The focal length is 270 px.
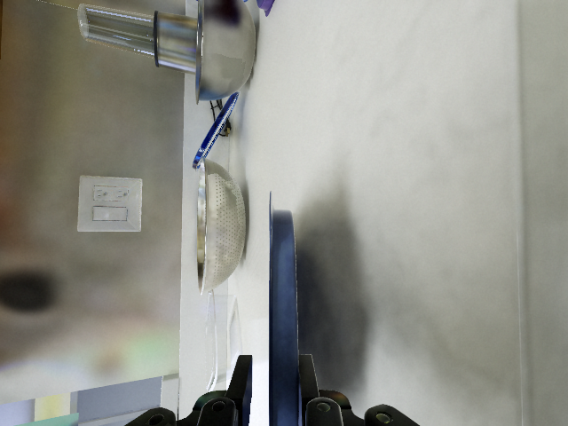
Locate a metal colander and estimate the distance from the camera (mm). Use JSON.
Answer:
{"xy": [211, 240], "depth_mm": 418}

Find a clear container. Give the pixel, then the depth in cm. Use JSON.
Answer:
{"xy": [216, 339], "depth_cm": 49.0}

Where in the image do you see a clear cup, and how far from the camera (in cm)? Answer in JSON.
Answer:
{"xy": [121, 35], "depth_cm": 53.1}

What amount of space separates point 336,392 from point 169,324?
2.115 ft

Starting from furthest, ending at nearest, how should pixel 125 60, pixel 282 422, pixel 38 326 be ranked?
pixel 125 60
pixel 38 326
pixel 282 422

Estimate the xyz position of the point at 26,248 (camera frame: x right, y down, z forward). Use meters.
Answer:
(-0.532, 0.072, 0.561)

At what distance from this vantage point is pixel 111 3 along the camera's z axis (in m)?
0.588

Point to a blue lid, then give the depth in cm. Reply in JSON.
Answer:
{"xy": [227, 107], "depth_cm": 49.8}

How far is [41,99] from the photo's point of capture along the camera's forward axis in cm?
57.8

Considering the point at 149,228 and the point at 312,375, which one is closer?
the point at 312,375

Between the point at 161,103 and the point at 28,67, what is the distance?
10.12 inches

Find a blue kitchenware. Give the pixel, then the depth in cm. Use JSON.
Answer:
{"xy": [278, 286], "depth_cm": 13.2}

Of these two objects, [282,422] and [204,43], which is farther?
[204,43]

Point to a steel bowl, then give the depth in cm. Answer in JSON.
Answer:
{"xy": [214, 36], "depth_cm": 38.2}

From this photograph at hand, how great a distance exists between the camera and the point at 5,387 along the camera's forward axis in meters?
0.542

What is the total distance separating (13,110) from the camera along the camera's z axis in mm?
561

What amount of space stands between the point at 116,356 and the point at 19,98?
587mm

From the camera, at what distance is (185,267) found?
648mm

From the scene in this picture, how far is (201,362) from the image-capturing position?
65.4cm

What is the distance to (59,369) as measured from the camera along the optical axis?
573 mm

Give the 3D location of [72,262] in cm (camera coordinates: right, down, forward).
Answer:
(-45.7, 10.6, 58.7)

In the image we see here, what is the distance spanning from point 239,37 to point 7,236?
0.600 m

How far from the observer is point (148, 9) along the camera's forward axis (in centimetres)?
60.4
